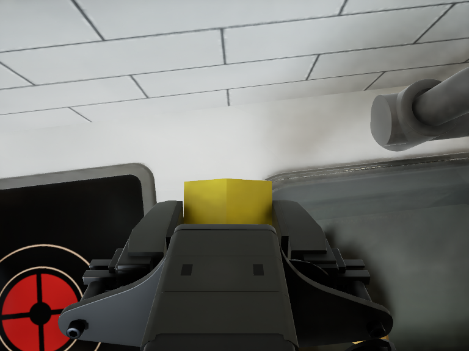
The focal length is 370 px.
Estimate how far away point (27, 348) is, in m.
0.244
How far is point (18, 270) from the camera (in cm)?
24.9
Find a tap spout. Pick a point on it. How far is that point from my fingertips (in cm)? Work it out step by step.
Where the fingertips would meet: at (228, 221), depth ≈ 17.0 cm
Tap spout: at (445, 103), depth ≈ 18.3 cm
Ahead = object depth − fingertip depth = 18.3 − 17.0 = 1.3 cm
Right of the fingertips ≈ 10.8 cm
Down from the fingertips ≈ -5.7 cm
Distance = √(ahead² + right² + down²) = √(1.3² + 10.8² + (-5.7)²) = 12.3 cm
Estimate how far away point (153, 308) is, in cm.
7.3
